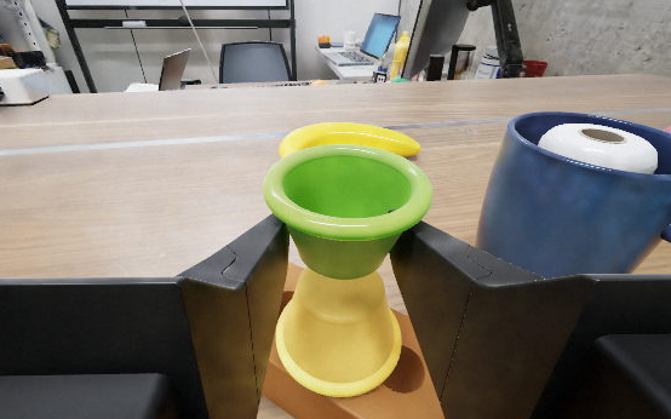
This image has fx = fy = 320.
> I want to know how far the green stacking cup at column 332, row 181 is from the silver laptop at column 379, row 24.
189.3 cm.
> distance from the surface at column 646, row 108 to the small yellow stacking cup at column 327, row 360?
73.7 cm.
> please estimate depth for the green stacking cup at column 332, row 181
12.0 cm.
> How far back from the lens is the surface at column 389, row 196?
11.3 cm.
> How far is the small yellow stacking cup at column 327, row 360 from where the picture was taken?
11.8 cm.
> Does the camera see the surface at column 107, row 210 from a shorter distance than the silver laptop at column 379, row 24?
Yes.
